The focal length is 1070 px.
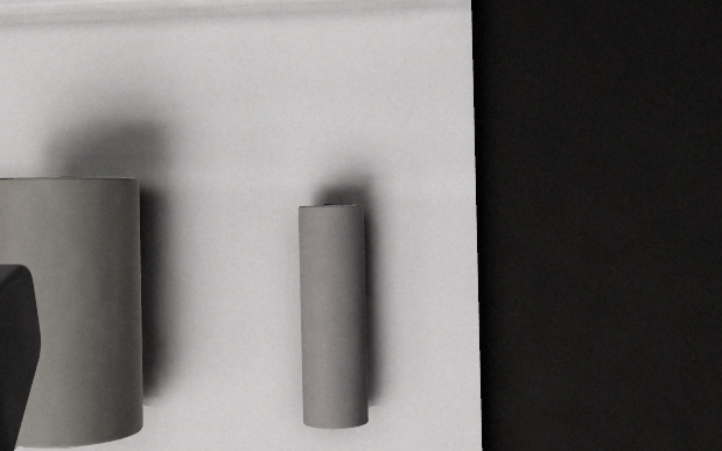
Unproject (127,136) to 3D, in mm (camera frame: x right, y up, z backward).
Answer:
(-56, 21, -256)

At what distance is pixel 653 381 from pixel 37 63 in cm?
16.6

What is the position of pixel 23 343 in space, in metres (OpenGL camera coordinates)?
(-0.034, -0.012, -0.107)

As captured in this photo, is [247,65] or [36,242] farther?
[247,65]

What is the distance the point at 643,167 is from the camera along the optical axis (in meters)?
0.25

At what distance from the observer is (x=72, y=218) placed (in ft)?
0.74

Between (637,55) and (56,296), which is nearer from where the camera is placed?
(56,296)

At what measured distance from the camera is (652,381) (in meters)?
0.25

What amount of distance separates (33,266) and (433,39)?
4.09 inches

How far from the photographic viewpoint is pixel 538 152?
255 mm

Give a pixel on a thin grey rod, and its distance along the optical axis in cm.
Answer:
(333, 260), 23.8 cm

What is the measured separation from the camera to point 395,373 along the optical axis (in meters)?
0.25

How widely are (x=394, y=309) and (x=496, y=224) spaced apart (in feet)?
0.10

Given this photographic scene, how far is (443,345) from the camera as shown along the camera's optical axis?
252 millimetres

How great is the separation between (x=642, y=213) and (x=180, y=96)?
0.371 feet

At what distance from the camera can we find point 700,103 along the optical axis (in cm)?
25.2

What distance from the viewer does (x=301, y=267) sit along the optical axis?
0.797 feet
